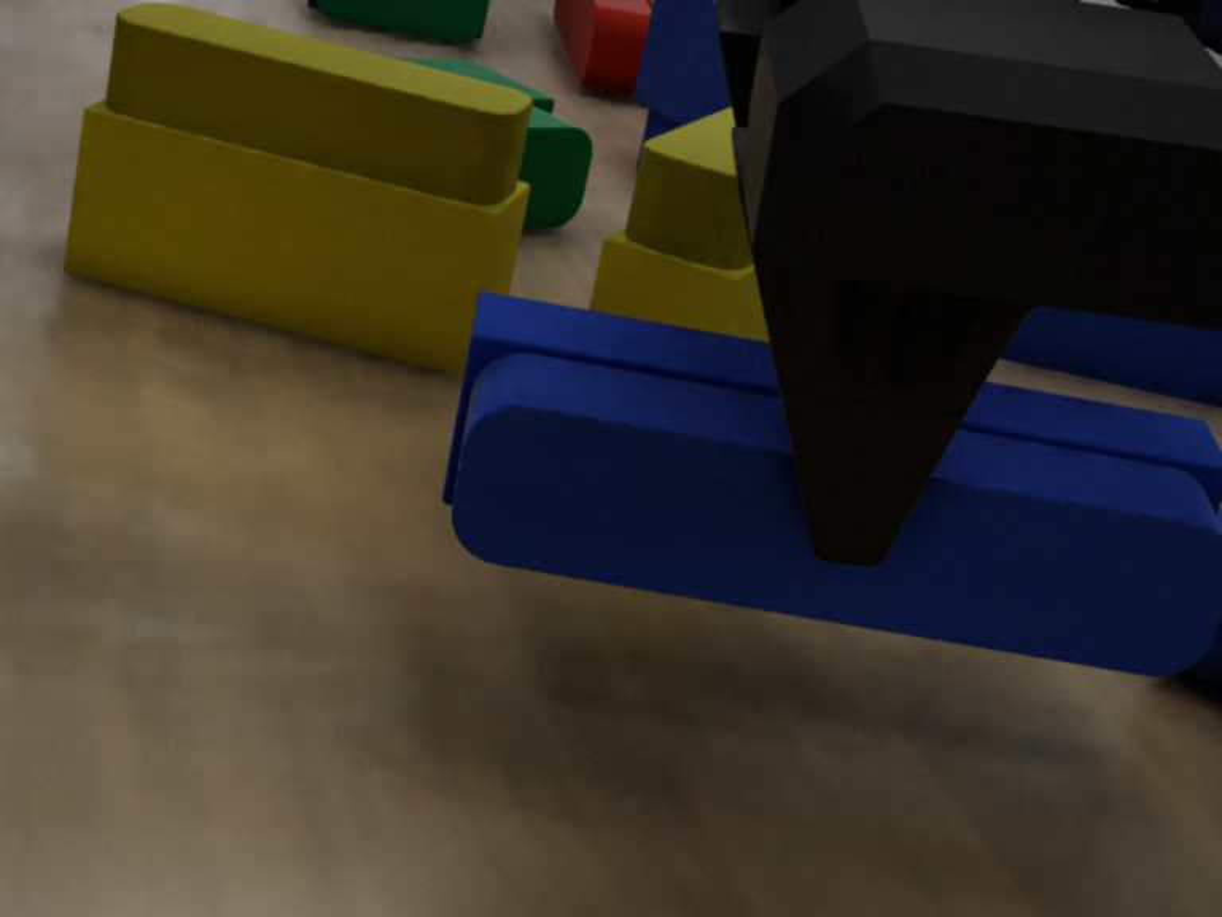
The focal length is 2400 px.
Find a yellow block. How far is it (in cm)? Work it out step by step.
Position in the image: (331, 140)
Opposite edges: (81, 130), (520, 240)
Apparent size = sqrt((520 - 81)**2 + (240 - 130)**2) = 453 px
Real size ~ 9.8 cm
Distance from the camera = focal length * real size / apparent size = 2400 * 9.8 / 453 = 51.9 cm
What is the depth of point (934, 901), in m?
0.36
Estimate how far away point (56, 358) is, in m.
0.49
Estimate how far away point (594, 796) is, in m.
0.36
